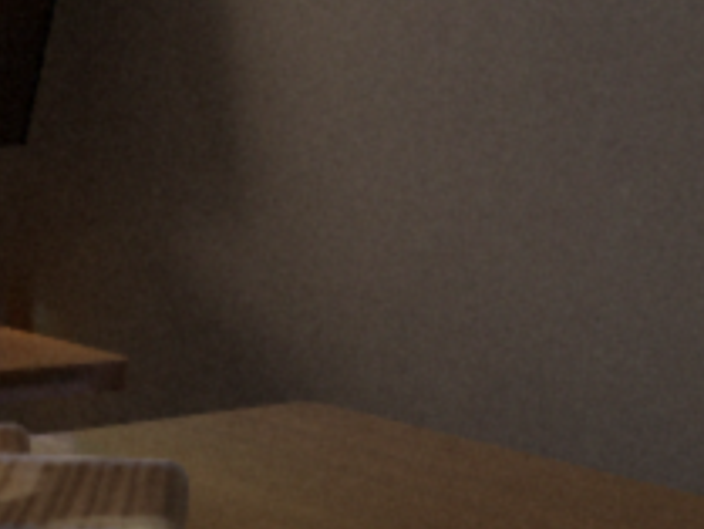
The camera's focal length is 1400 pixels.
Query: dist point column 11, row 32 to point column 116, row 480? Answer in meters.
Result: ~0.422 m
Query: What's the distance to point column 634, row 527 from the camera position? Answer in meters.
Result: Looks like 0.397 m.
Query: What distance separates point column 634, row 527 from point column 368, row 463? Answer in meters.
Result: My estimate is 0.093 m.
